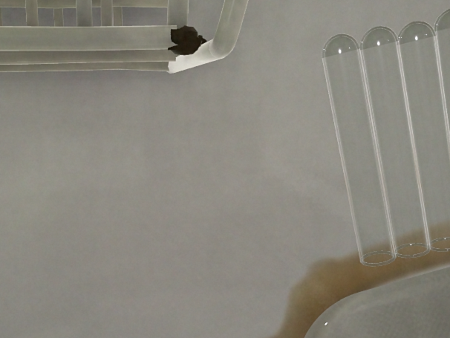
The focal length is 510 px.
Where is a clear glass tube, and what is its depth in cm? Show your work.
Pixel: (365, 189)
Edge pixels: (337, 34), (377, 265)
Apparent span = sqrt((377 - 337)**2 + (265 - 34)**2) = 234 px
Physical span ~ 7.2 cm
Depth = focal length * physical span / apparent span = 510 * 7.2 / 234 = 15.7 cm
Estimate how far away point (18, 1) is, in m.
0.136
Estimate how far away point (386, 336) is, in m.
0.174
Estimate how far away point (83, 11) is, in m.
0.083
